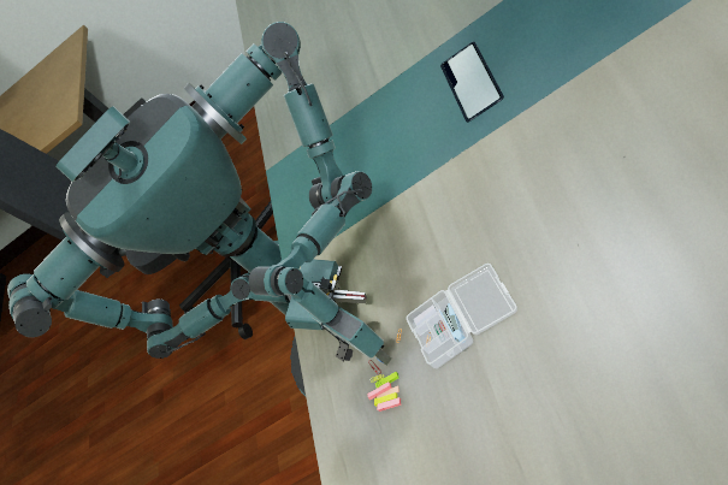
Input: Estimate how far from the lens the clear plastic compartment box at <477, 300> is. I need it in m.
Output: Its depth is about 1.77 m.
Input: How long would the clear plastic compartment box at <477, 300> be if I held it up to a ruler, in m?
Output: Looks like 0.20 m.
